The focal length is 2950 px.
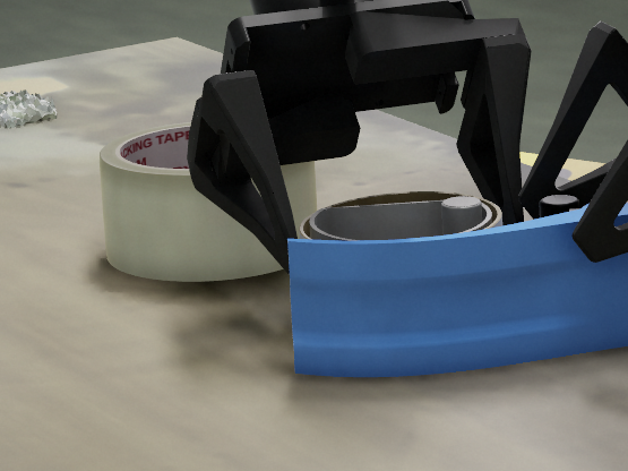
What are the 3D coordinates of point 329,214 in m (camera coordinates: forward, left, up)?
(1.172, -0.006, 0.008)

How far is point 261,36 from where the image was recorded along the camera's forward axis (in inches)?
46.73

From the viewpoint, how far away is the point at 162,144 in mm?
1318

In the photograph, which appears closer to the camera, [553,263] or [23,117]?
[553,263]

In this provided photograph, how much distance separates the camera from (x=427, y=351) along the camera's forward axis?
3.675ft

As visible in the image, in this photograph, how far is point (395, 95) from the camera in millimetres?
1243

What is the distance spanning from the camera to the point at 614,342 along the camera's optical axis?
1.14m

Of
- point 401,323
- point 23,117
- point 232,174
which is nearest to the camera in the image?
point 401,323

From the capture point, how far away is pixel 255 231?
3.864 ft

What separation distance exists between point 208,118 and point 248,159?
27mm

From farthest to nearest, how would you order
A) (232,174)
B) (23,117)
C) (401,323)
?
(23,117) > (232,174) > (401,323)

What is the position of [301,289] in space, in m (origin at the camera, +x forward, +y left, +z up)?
(1.123, 0.005, -0.020)

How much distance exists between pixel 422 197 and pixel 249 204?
2.77 inches

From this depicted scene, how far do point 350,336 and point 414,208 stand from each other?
7.6cm

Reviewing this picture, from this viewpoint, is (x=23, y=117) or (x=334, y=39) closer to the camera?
(x=334, y=39)

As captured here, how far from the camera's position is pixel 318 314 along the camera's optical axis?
3.687 ft

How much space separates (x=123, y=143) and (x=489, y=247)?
9.54 inches

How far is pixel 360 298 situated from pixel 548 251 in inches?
2.91

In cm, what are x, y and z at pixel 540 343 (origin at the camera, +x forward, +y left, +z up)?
(113.0, -8.7, -4.1)

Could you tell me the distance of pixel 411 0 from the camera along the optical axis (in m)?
1.20

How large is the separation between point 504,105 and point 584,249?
94 mm

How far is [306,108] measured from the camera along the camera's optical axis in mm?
1219
